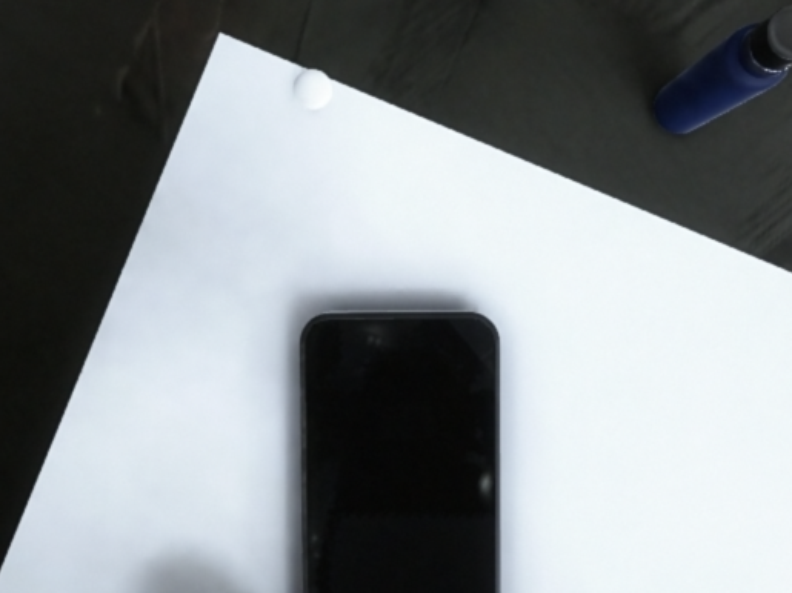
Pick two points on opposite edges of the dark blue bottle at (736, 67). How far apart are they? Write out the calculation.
Real size ≈ 8.9 cm
Opposite edges: (722, 41), (753, 98)
Size in pixels = √((753 - 722)² + (98 - 41)²) = 65 px
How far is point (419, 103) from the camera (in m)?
0.761
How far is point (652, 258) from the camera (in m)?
0.153
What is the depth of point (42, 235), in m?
0.769
